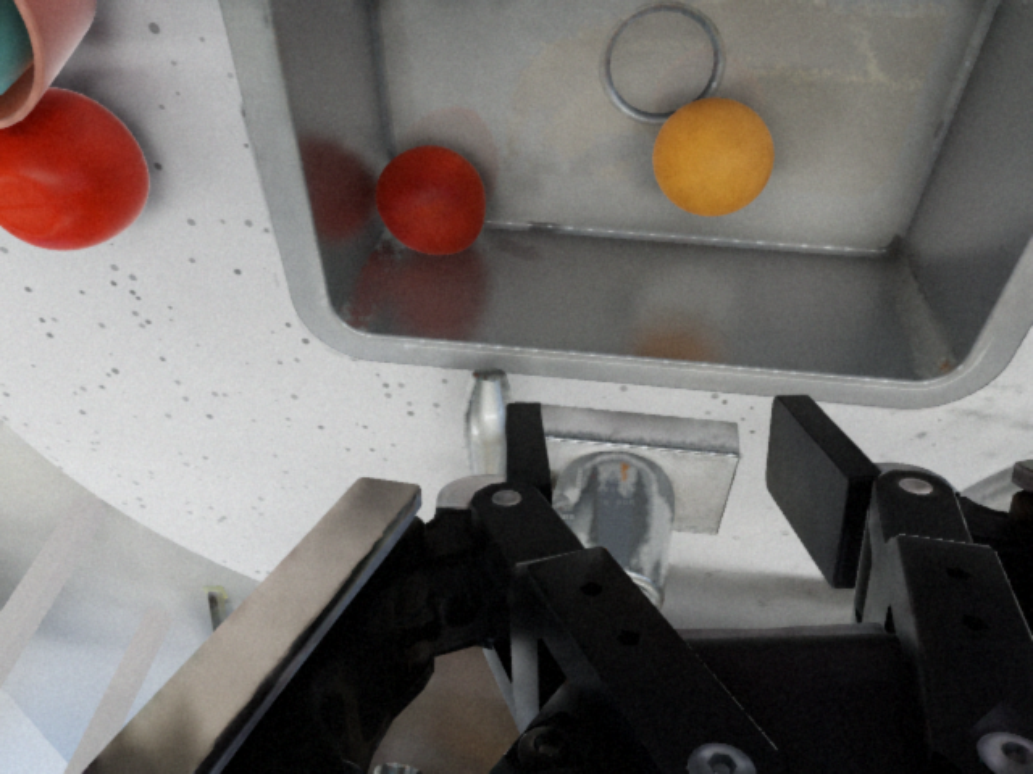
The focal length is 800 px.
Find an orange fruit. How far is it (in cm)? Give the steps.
Pixel: (720, 155)
Edges: (652, 156), (774, 156)
Size in pixels = 774 - 652 = 122 px
Actual size ≈ 4.1 cm
Distance = focal length × actual size / size in pixels = 800 × 4.1 / 122 = 26.9 cm
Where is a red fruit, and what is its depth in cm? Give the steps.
Pixel: (449, 207)
Edges: (376, 199), (485, 199)
Size in pixels = 485 - 376 = 109 px
Actual size ≈ 4.2 cm
Distance = focal length × actual size / size in pixels = 800 × 4.2 / 109 = 30.8 cm
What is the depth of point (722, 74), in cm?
28.6
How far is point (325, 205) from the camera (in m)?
0.276
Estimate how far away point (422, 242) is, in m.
0.309
